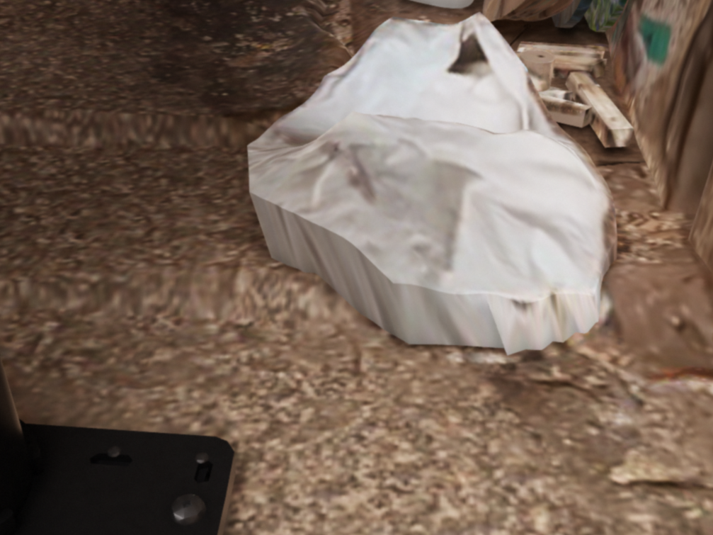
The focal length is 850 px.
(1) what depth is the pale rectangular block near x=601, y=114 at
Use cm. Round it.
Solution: Maybe 54 centimetres.
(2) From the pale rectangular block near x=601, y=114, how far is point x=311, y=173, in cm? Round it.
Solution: roughly 23 centimetres
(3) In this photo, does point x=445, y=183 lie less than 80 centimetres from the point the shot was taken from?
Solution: Yes
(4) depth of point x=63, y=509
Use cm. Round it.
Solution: It's 30 centimetres away.
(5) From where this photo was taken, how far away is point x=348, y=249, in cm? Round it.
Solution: I'd estimate 37 centimetres.
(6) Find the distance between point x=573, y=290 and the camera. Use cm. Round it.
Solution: Looks like 39 centimetres.
